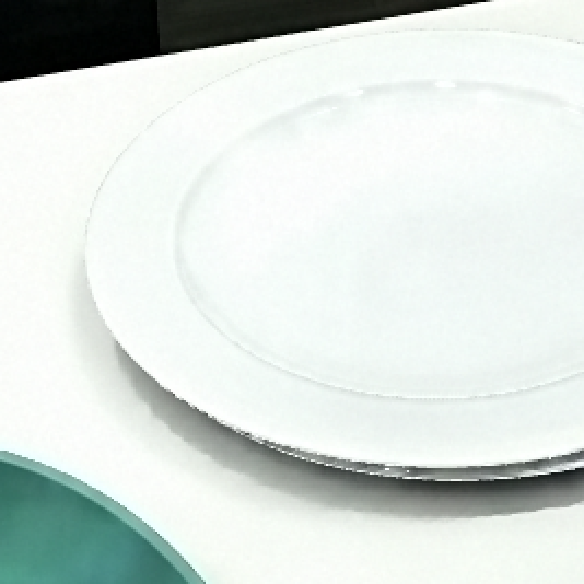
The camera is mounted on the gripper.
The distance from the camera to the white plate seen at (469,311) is twelve inches.
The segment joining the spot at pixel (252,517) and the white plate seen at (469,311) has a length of three inches.
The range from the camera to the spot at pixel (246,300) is twelve inches.
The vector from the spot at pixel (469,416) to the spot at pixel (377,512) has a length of one inch.
